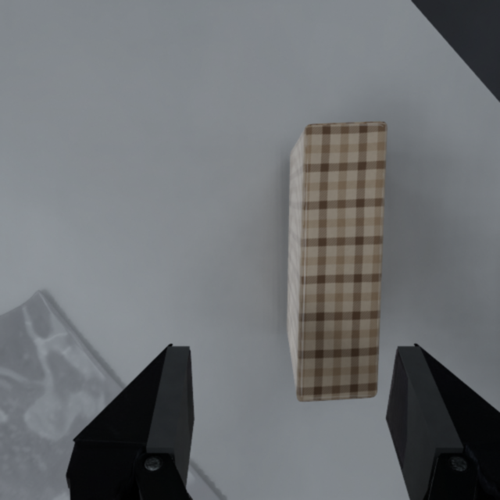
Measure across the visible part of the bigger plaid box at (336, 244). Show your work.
Physical size ≈ 10.3 cm
Edge pixels: (333, 399), (339, 122)
Apparent size = sqrt((339 - 333)^2 + (399 - 122)^2) = 277 px
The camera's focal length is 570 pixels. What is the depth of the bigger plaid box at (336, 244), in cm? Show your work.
Distance from the camera = focal length * physical size / apparent size = 570 * 10.3 / 277 = 21.2 cm
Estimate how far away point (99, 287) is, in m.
0.32
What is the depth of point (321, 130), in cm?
20.9
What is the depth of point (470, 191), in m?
0.31
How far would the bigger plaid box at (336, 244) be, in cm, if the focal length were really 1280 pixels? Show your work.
Distance from the camera = focal length * physical size / apparent size = 1280 * 10.3 / 277 = 47.6 cm
